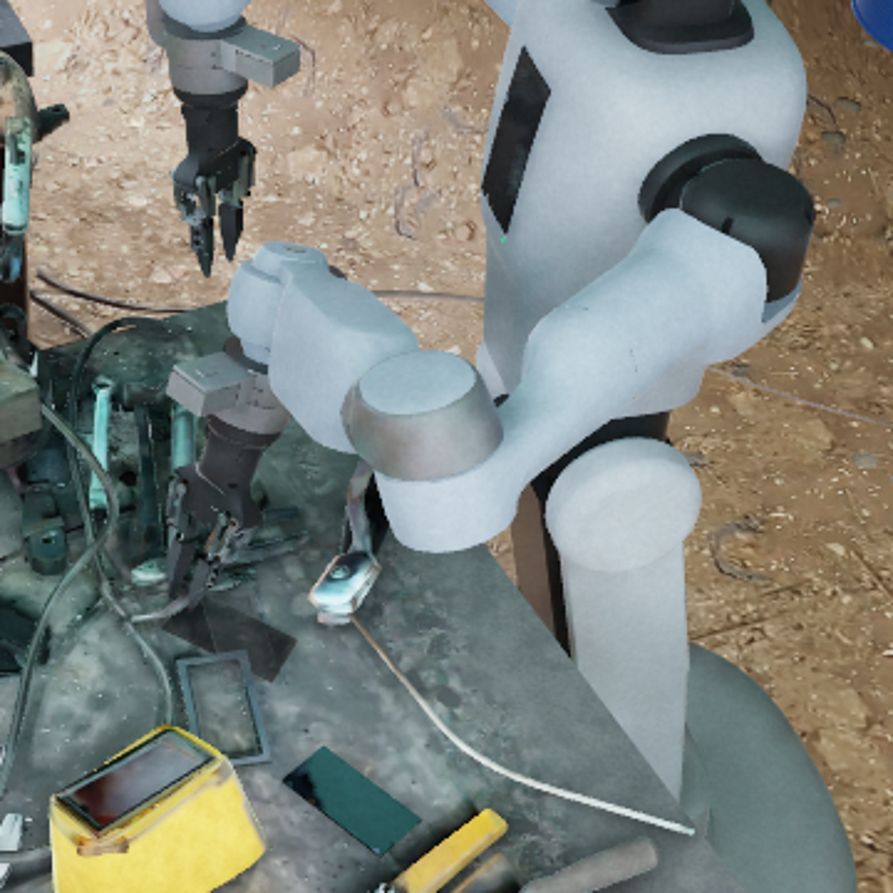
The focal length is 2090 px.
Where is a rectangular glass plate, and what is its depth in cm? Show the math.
Location: (363, 809)
Opposite edges: (302, 762), (401, 838)
Apparent span = √((401 - 302)² + (838 - 762)²) = 125 px
Actual span ≈ 10.8 cm
Distance from the camera = focal length × actual span / apparent span = 2090 × 10.8 / 125 = 180.6 cm
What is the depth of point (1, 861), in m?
1.619
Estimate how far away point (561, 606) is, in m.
2.053
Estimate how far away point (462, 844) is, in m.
1.664
